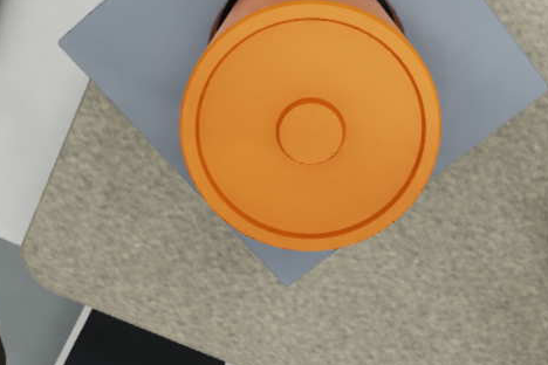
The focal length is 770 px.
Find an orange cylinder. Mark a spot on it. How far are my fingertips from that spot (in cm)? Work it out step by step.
Where the fingertips would meet: pixel (310, 288), depth: about 10.8 cm
Orange cylinder: pixel (269, 158), depth: about 14.4 cm
Forward = object depth - fingertip depth = 14.4 - 10.8 = 3.6 cm
Right of the fingertips: about -0.8 cm
Down from the fingertips: about -1.8 cm
Straight-line distance = sqrt(forward^2 + right^2 + down^2) = sqrt(3.6^2 + (-0.8)^2 + (-1.8)^2) = 4.1 cm
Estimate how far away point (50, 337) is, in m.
1.18
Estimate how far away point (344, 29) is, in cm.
13.7
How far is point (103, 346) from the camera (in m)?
0.69
